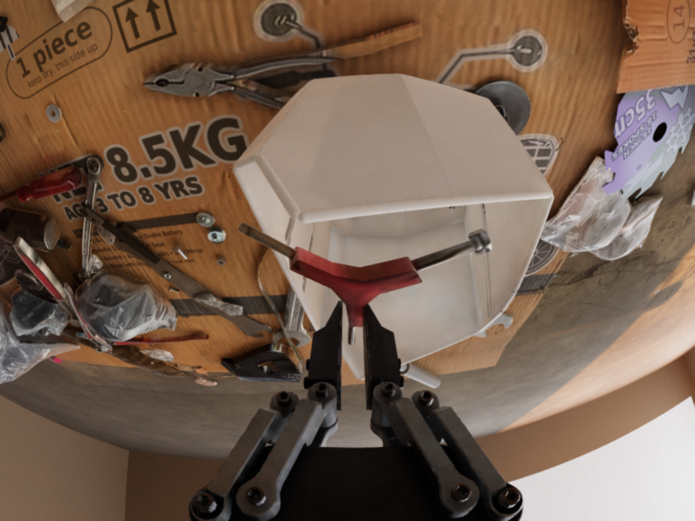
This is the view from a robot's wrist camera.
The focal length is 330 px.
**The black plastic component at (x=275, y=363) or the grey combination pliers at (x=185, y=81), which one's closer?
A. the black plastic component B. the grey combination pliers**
B. the grey combination pliers

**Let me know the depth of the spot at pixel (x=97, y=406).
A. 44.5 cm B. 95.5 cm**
B. 95.5 cm

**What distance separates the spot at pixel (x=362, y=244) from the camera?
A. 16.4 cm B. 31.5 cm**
B. 31.5 cm

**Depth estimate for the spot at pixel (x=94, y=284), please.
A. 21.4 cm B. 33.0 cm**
B. 33.0 cm

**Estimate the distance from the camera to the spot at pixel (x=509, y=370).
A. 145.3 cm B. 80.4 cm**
B. 80.4 cm

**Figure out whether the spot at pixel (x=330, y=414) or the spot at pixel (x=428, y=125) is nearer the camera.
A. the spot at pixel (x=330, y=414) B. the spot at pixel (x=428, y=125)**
A. the spot at pixel (x=330, y=414)

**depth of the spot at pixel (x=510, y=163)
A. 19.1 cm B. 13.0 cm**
B. 13.0 cm

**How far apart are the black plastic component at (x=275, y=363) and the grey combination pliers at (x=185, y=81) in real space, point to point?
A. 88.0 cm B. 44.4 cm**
B. 44.4 cm

